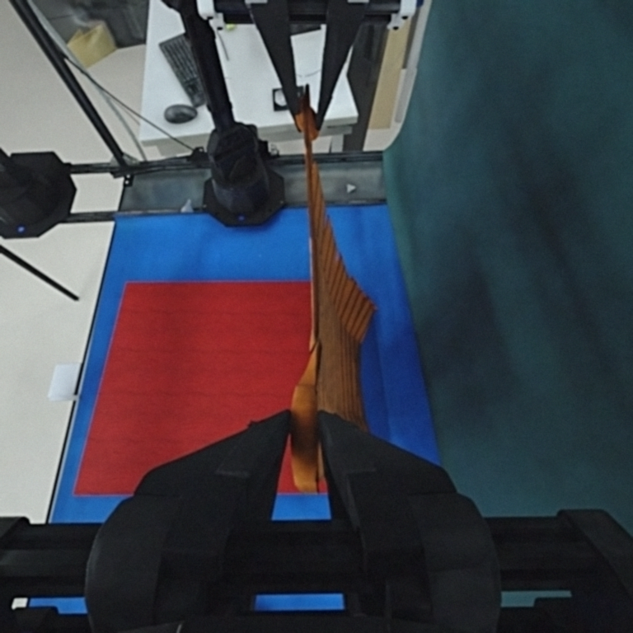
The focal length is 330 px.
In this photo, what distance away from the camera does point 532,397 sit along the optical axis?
383 mm

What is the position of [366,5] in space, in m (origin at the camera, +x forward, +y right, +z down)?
(0.225, 0.034, -0.213)

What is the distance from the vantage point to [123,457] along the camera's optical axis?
55.1 cm

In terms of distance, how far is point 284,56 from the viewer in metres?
0.24

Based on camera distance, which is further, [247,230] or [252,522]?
[247,230]

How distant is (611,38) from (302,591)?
417 millimetres

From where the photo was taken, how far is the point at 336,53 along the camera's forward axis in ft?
0.79

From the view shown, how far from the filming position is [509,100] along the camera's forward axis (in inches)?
15.44

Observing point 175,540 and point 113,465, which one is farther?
point 113,465

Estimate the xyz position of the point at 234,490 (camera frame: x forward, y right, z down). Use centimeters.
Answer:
(7.5, -1.9, 4.0)

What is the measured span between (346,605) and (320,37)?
1531 mm

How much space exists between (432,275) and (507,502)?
389 mm

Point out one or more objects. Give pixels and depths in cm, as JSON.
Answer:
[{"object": "polo shirt", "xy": [338, 384], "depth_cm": 46.0}, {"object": "mouse", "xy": [189, 113], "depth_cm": 98.8}]

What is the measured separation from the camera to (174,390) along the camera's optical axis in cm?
59.5

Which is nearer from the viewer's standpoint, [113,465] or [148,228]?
[113,465]

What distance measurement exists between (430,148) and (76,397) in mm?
858

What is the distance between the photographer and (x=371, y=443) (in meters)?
0.10

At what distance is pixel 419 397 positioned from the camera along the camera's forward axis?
662mm
